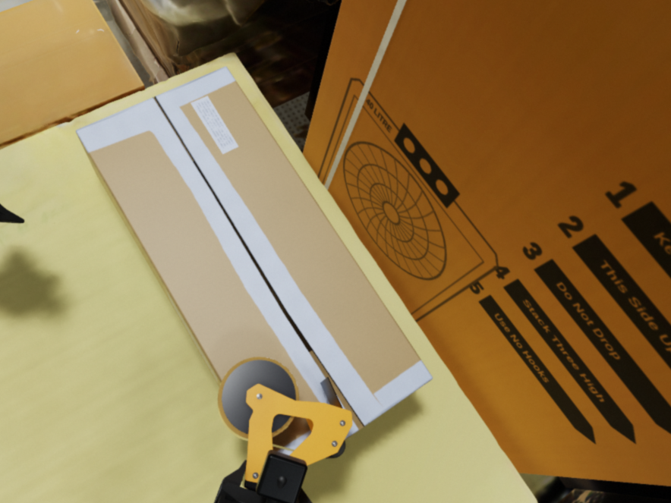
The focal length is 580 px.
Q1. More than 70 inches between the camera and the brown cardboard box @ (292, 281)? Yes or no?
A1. No

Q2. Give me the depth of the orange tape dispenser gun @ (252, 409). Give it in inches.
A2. 27.6 inches

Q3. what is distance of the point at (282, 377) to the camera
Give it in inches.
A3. 28.6 inches

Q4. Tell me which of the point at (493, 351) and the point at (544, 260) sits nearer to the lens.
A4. The point at (544, 260)

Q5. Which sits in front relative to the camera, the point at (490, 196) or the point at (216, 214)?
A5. The point at (490, 196)

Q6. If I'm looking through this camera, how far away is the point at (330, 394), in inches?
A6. 29.8 inches

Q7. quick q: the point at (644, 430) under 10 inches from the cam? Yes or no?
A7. No

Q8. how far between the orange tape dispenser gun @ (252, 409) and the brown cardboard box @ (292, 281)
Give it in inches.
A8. 8.2 inches

